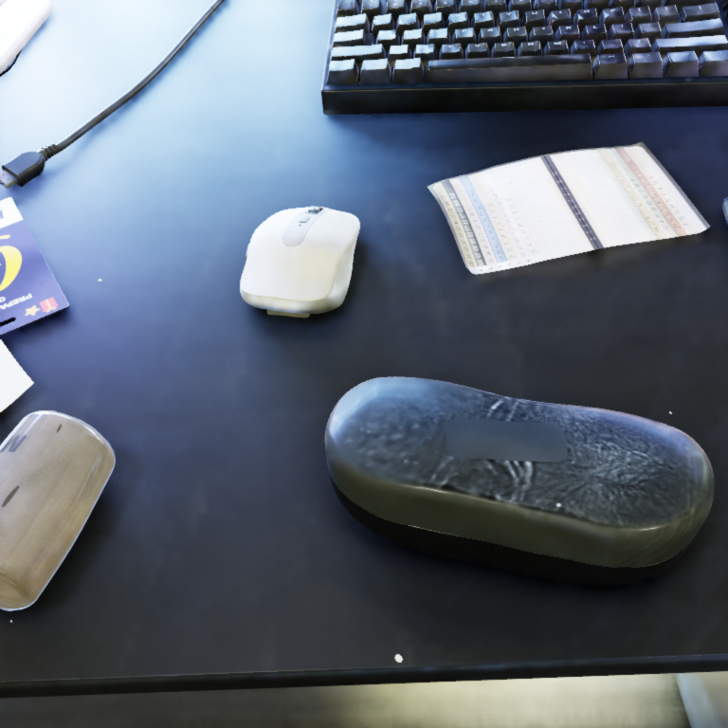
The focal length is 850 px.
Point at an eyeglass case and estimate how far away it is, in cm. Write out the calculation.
Pixel: (596, 476)
Endpoints: (326, 451), (706, 516)
Size in pixels = sqrt((706 - 326)**2 + (516 - 451)**2) = 386 px
Physical size ~ 15.8 cm
Distance from the camera = focal length * physical size / size in pixels = 850 * 15.8 / 386 = 34.8 cm
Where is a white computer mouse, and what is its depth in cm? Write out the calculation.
Pixel: (297, 249)
Endpoints: (246, 251), (351, 270)
Size in pixels = sqrt((351 - 246)**2 + (270 - 251)**2) = 107 px
Physical size ~ 6.2 cm
Distance from the camera = focal length * physical size / size in pixels = 850 * 6.2 / 107 = 49.3 cm
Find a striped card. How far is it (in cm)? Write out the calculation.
Pixel: (589, 193)
Endpoints: (449, 226), (676, 183)
Size in pixels = sqrt((676 - 449)**2 + (226 - 183)**2) = 231 px
Physical size ~ 15.0 cm
Distance from the camera = focal length * physical size / size in pixels = 850 * 15.0 / 231 = 55.2 cm
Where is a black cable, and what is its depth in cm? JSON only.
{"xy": [30, 170], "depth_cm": 59.8}
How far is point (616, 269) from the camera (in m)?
0.499
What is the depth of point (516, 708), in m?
1.045
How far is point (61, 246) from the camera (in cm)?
55.2
